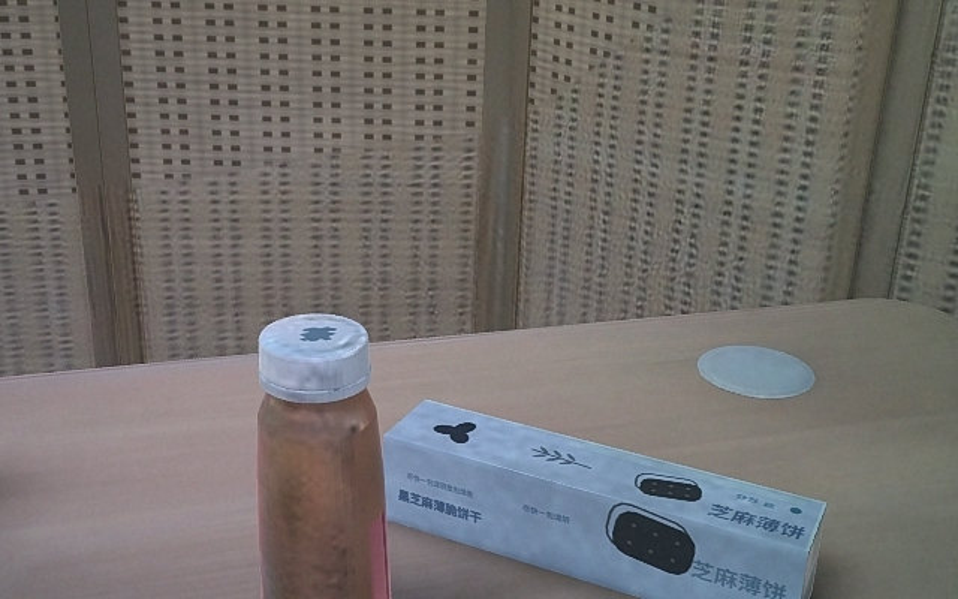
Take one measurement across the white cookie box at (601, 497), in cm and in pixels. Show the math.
Actual span: about 6.4 cm
Opposite edges: (580, 579), (614, 447)
Span in the image = sqrt((614 - 580)^2 + (579 - 447)^2) = 136 px
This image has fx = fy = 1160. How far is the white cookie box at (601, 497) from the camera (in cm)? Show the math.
Distance from the camera = focal length * actual span / span in the image = 1160 * 6.4 / 136 = 54.6 cm
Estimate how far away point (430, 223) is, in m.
1.469
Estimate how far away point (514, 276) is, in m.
1.471
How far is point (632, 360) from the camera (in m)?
0.771
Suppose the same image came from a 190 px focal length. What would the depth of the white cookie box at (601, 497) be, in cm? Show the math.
Distance from the camera = focal length * actual span / span in the image = 190 * 6.4 / 136 = 8.9 cm
